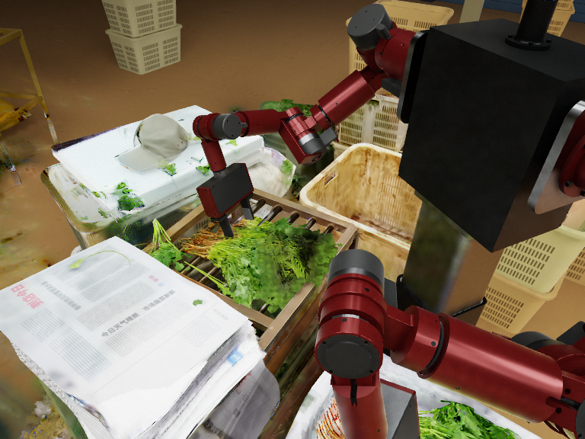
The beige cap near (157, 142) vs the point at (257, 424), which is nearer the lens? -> The point at (257, 424)
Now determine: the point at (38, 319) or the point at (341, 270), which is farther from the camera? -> The point at (38, 319)
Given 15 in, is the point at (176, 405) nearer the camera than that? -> No
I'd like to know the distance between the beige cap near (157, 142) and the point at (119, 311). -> 28.4 in
